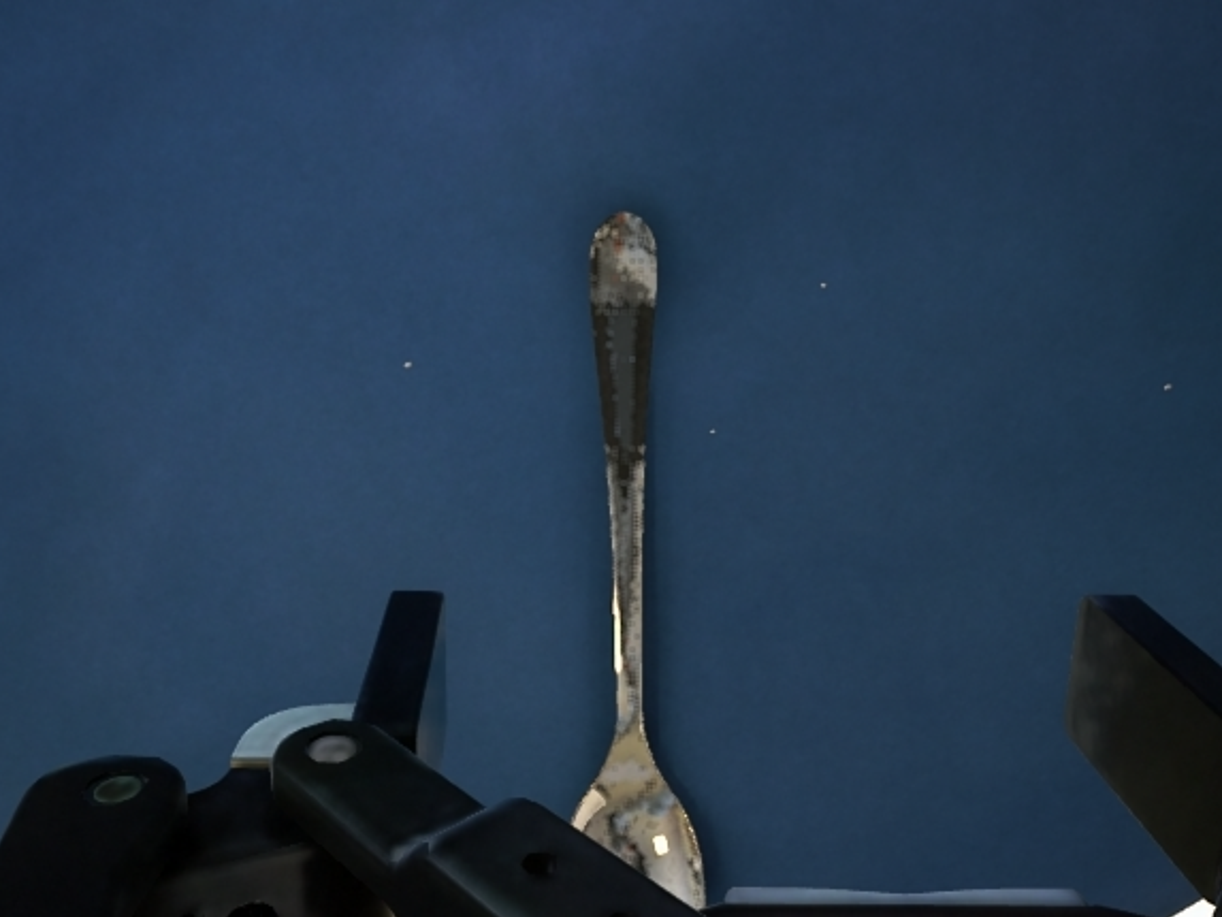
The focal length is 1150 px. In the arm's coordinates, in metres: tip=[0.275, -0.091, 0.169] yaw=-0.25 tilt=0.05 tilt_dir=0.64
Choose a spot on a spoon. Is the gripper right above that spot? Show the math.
Spoon: at (668, 851)
Going straight down, the gripper lands at: (679, 479)
Error right in the picture ≈ 0.002 m
Error up in the picture ≈ -0.088 m
Picture right, in the arm's axes = (cos(yaw), sin(yaw)) = (cos(-0.25), sin(-0.25)) = (0.969, -0.247)
Picture up, in the arm's axes = (-sin(yaw), cos(yaw)) = (0.247, 0.969)
Move = error right × picture right + error up × picture up = 0.002 × (0.969, -0.247) + (-0.088) × (0.247, 0.969) = (-0.020, -0.086) m
Goal = tip + move = (0.275, -0.091) + (-0.020, -0.086) = (0.255, -0.177) m
Distance to move = √((-0.020)² + (-0.086)²) = 0.088 m
Lined up (within 0.02 m)? 0.088 ≥ 0.02, so no
